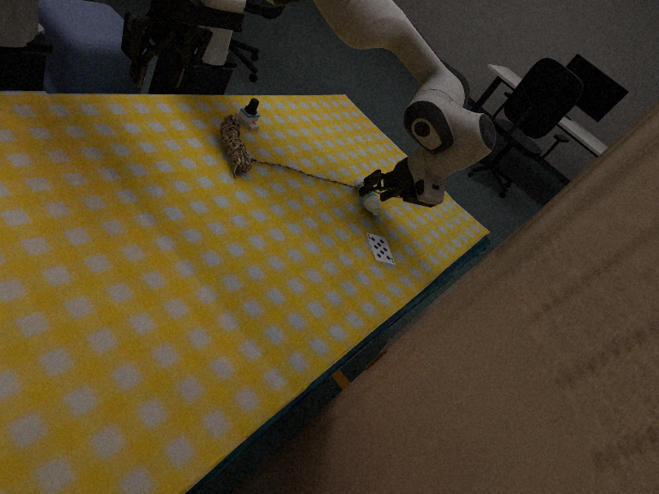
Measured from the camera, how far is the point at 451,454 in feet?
1.457

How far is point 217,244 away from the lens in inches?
29.65

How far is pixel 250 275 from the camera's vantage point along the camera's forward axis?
74.2cm

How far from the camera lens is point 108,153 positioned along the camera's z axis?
0.771 metres

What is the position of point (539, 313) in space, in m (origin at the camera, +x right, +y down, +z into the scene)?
(0.195, 0.062, 0.406)

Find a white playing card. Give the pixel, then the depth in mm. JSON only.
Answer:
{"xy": [377, 244], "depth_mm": 1005}

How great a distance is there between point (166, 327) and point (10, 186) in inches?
12.04

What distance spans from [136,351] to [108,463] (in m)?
0.136

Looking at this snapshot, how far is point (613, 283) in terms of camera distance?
354 millimetres

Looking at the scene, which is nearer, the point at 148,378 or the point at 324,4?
the point at 148,378

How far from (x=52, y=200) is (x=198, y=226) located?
217 mm

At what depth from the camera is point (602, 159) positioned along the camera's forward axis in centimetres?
40.1

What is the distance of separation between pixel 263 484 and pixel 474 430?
21.29 inches

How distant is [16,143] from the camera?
0.682 metres

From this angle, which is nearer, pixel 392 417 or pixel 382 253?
pixel 392 417

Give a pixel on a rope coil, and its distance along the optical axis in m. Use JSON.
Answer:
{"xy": [232, 142], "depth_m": 0.926}

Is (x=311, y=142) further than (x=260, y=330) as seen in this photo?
Yes

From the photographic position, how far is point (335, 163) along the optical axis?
3.878ft

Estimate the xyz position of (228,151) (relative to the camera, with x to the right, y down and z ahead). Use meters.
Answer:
(-0.214, -0.203, 0.927)
